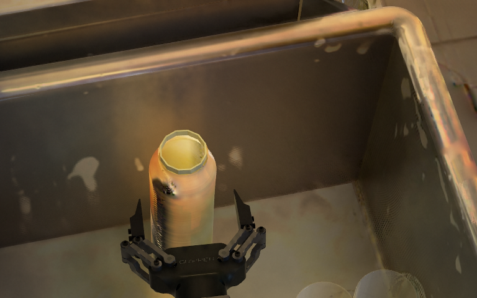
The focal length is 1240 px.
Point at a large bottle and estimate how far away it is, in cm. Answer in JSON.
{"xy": [191, 223], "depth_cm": 124.6}
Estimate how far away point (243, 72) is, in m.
1.218
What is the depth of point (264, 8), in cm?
120.7
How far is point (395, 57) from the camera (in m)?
1.234
